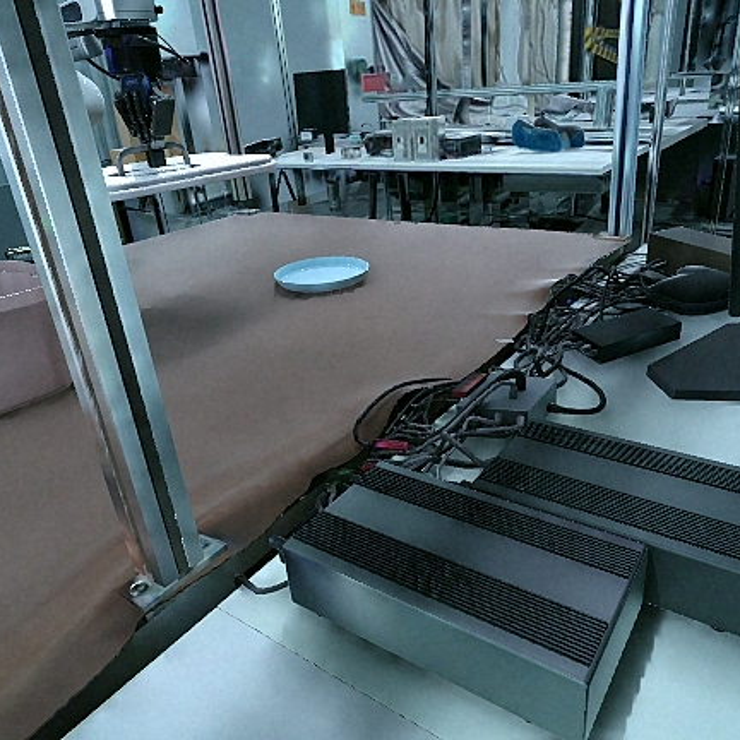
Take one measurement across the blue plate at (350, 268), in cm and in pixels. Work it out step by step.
Real span: about 18.1 cm
Edge pixels: (276, 279), (368, 269)
Span in the image = sqrt((368 - 276)^2 + (279 - 269)^2) = 93 px
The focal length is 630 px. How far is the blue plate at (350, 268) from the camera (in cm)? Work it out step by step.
Distance from the camera = focal length * real span / span in the image = 630 * 18.1 / 93 = 122.6 cm
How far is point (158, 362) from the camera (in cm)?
91.9
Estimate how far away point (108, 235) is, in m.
0.39
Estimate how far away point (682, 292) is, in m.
0.97
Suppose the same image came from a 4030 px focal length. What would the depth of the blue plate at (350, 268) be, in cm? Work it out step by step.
Distance from the camera = focal length * real span / span in the image = 4030 * 18.1 / 93 = 784.3 cm
